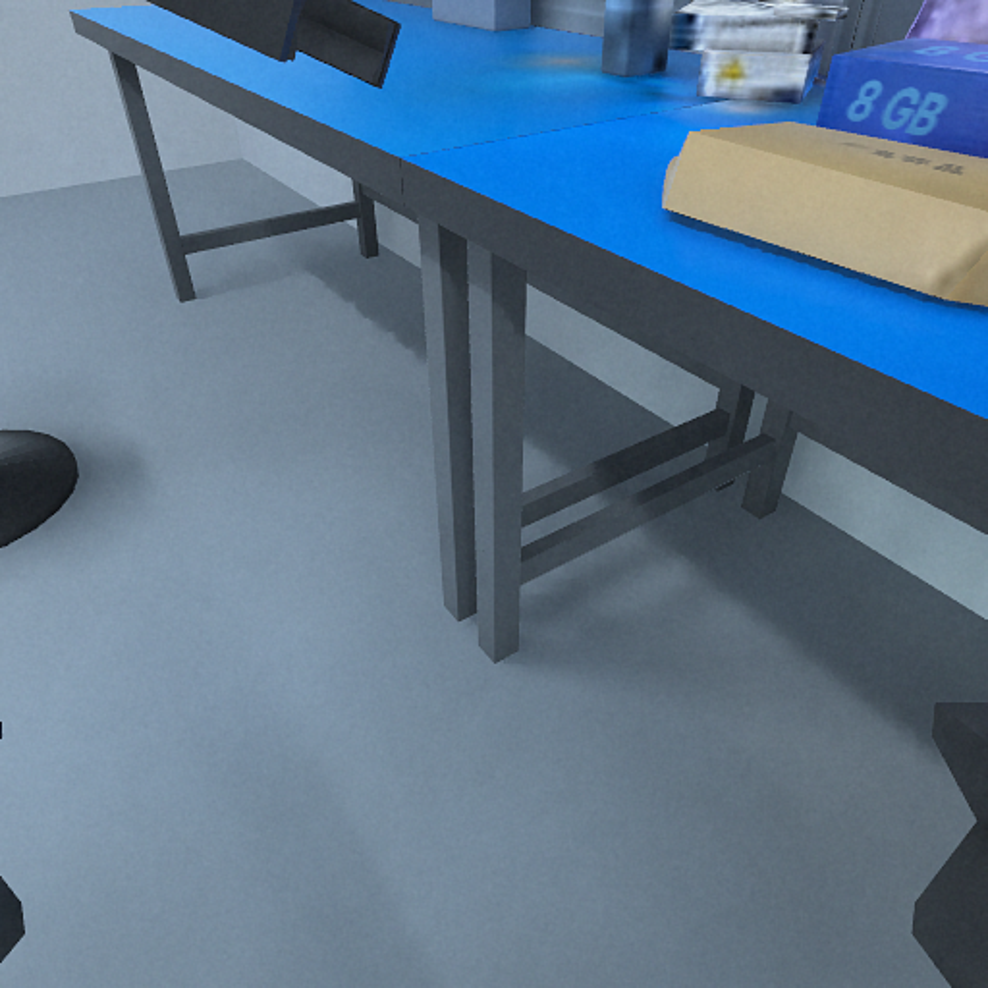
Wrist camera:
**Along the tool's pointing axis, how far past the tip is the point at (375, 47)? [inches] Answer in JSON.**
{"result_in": 9}

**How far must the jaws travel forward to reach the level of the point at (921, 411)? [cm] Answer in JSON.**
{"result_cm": 35}

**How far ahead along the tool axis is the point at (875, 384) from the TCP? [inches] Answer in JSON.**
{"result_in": 15}

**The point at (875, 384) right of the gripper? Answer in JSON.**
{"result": true}

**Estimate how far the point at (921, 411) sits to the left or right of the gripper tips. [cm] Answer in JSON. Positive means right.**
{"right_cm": 24}

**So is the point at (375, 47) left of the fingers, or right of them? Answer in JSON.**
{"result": "left"}

